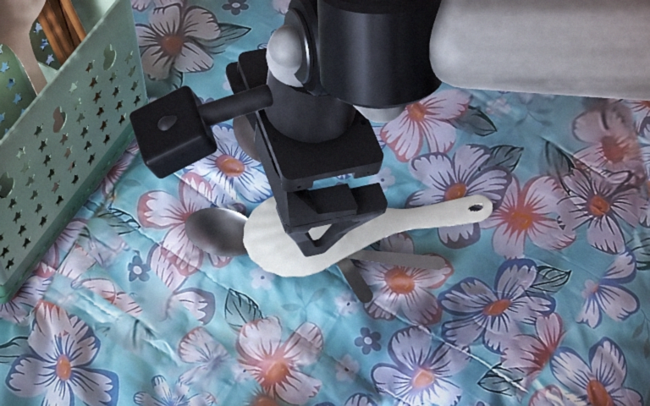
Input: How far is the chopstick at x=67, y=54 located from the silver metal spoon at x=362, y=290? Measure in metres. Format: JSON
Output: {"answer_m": 0.259}
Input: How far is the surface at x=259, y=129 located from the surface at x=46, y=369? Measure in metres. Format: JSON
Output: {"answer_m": 0.226}
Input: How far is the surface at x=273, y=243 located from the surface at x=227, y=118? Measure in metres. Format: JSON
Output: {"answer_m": 0.159}
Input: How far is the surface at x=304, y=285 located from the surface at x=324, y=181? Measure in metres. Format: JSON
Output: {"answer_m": 0.085}
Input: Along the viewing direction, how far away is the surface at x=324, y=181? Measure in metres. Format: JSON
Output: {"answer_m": 1.046}
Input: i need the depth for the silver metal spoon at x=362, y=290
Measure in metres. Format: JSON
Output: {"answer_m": 0.995}
